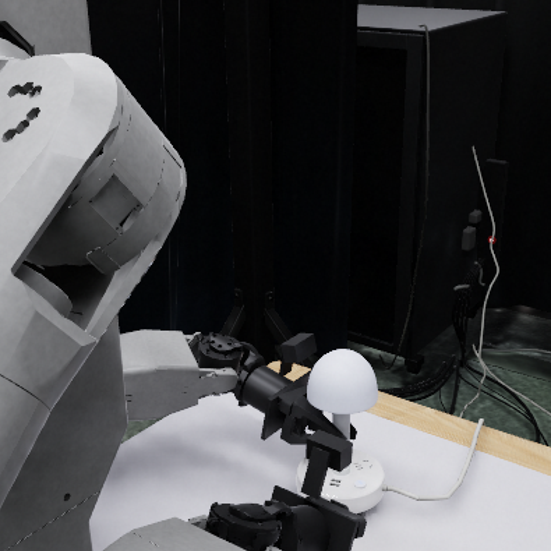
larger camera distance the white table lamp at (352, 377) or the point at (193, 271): point at (193, 271)
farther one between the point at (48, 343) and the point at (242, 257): point at (242, 257)
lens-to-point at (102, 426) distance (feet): 2.6
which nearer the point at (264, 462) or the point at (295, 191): point at (264, 462)
